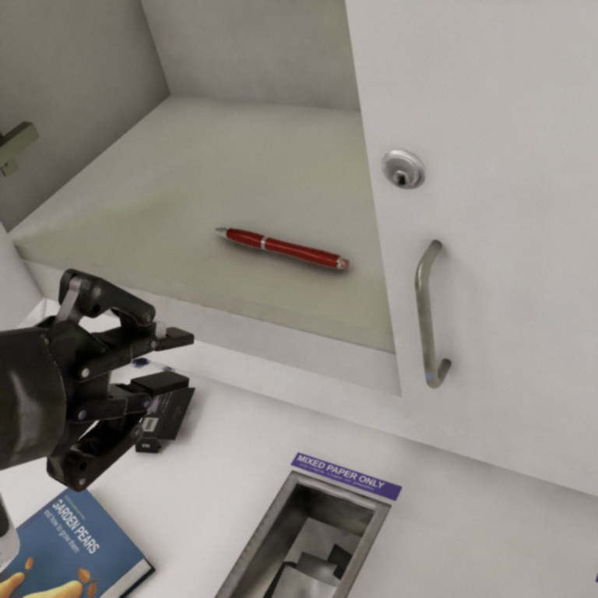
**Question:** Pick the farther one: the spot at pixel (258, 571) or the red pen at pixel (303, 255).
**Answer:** the spot at pixel (258, 571)

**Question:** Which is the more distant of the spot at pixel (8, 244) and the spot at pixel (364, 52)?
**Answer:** the spot at pixel (8, 244)

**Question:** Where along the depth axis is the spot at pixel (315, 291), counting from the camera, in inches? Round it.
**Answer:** 24 inches

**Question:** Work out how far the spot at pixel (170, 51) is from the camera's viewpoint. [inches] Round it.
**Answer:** 34 inches

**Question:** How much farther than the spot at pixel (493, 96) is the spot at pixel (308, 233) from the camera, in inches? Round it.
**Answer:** 12 inches

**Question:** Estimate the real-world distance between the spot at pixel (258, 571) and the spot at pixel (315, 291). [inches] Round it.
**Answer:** 24 inches

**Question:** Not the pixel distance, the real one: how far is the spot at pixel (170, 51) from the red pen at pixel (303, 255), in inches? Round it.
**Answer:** 15 inches

